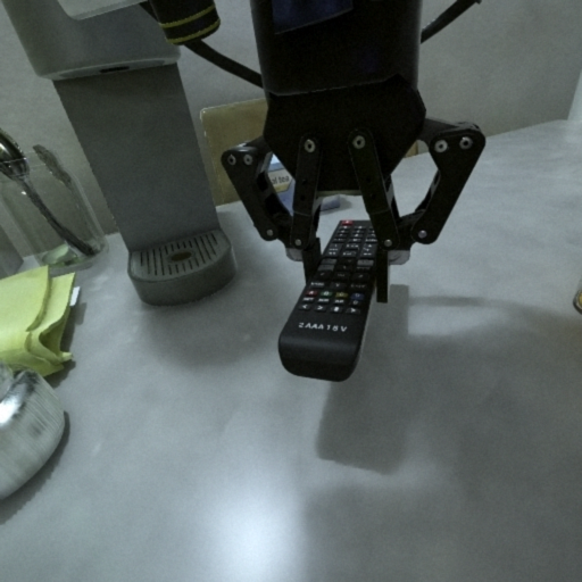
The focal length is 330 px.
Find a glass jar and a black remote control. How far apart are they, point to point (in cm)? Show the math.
Glass jar: pixel (28, 191), depth ~ 36.2 cm
Black remote control: pixel (334, 348), depth ~ 15.7 cm
Difference in the image plane ~ 33.3 cm
Depth difference = 36.2 - 15.7 = 20.5 cm
Total distance = sqrt(difference in the image plane**2 + depth difference**2) = sqrt(33.3**2 + 20.5**2) = 39.1 cm
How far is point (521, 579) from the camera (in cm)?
12.8
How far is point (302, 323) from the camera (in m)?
0.175
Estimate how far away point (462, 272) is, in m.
0.306
